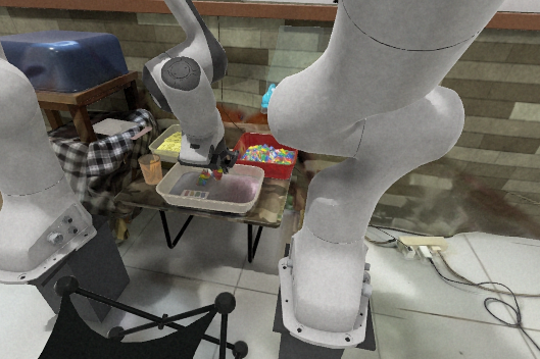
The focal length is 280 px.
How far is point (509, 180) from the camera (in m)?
0.915
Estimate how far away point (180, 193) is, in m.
0.787
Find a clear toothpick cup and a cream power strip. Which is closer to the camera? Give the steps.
Clear toothpick cup: pixel (152, 175), depth ≈ 80.8 cm
Cream power strip: pixel (408, 254), depth ≈ 95.2 cm
Depths: 80.8 < 95.2
Answer: clear toothpick cup
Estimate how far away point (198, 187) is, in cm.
81.1
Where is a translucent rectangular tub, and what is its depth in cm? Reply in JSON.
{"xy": [168, 181], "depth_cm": 79.9}
